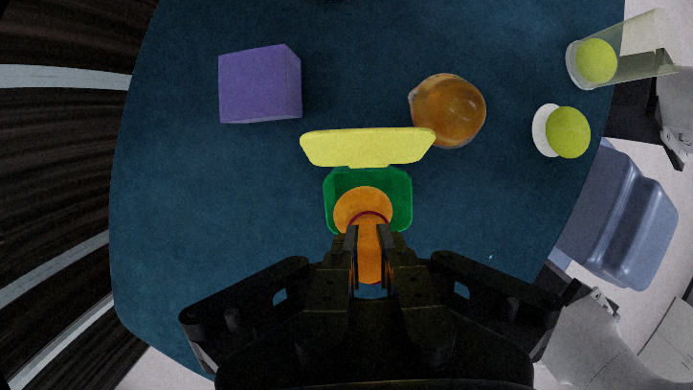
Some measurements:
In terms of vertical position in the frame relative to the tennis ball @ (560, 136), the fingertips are further down.
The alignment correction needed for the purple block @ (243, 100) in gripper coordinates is 0.12 metres left and 0.10 metres up.
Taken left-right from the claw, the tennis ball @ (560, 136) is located 0.23 metres right.
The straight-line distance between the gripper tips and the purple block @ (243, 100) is 0.18 metres.
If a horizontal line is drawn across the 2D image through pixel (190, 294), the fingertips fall above it.
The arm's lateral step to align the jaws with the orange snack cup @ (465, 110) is 0.10 metres right.
